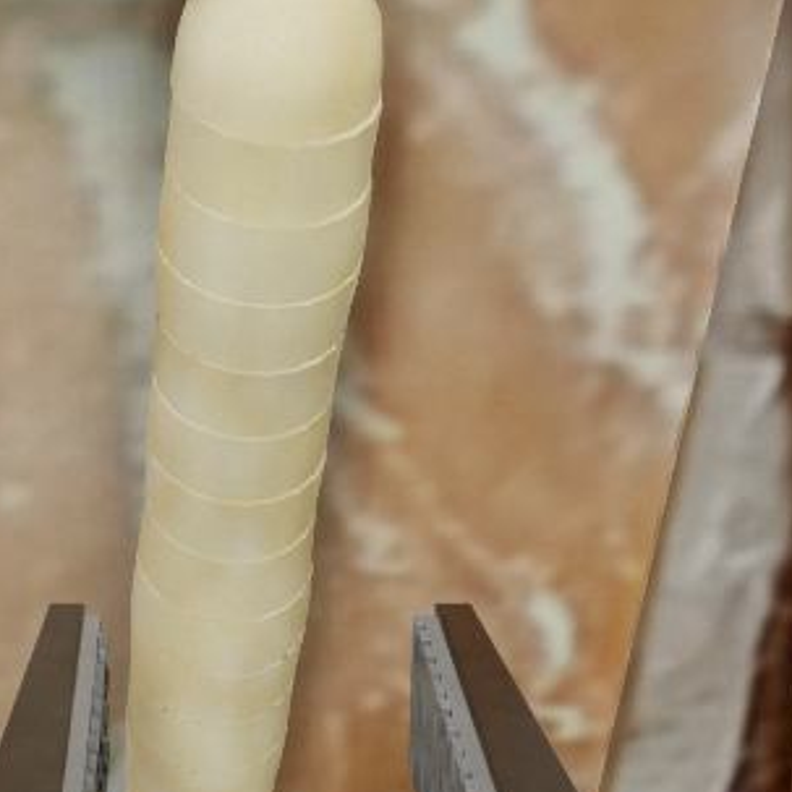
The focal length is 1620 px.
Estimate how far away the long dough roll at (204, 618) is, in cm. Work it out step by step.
True span ≈ 2.4 cm
Endpoints: (133, 610), (303, 630)
Span in pixels = sqrt((303 - 133)^2 + (630 - 610)^2) = 171 px
Distance from the camera = focal length * true span / span in pixels = 1620 * 2.4 / 171 = 22.7 cm
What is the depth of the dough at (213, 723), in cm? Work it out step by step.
True span ≈ 2.4 cm
Endpoints: (128, 712), (284, 733)
Span in pixels = sqrt((284 - 128)^2 + (733 - 712)^2) = 157 px
Distance from the camera = focal length * true span / span in pixels = 1620 * 2.4 / 157 = 24.8 cm
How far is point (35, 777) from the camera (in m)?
0.171
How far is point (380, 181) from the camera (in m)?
0.213
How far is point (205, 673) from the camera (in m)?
0.228
